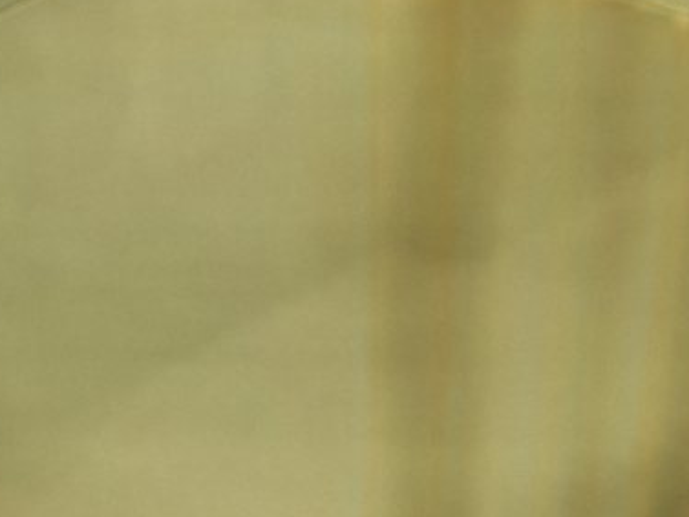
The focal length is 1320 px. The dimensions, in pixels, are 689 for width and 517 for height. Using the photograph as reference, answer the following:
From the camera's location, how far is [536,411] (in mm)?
76

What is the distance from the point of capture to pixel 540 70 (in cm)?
6.8

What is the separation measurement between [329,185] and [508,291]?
0.038ft

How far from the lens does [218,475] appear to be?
0.078 m

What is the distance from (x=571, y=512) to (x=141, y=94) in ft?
0.117

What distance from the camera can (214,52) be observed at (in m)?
0.067

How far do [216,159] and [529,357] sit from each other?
0.021 meters

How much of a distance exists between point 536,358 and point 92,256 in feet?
0.084

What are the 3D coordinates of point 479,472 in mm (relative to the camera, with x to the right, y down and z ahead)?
(8, 13, 78)

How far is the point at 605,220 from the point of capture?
0.235 feet

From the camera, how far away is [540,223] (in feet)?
0.235

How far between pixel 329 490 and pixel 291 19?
1.12 inches

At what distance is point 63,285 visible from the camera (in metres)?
0.073

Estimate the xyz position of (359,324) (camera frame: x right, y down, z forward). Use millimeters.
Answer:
(1, 4, 74)

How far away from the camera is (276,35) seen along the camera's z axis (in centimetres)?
6.7

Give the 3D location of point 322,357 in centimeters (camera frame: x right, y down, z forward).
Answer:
(-0.1, 0.6, 7.5)

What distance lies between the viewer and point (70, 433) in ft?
0.252
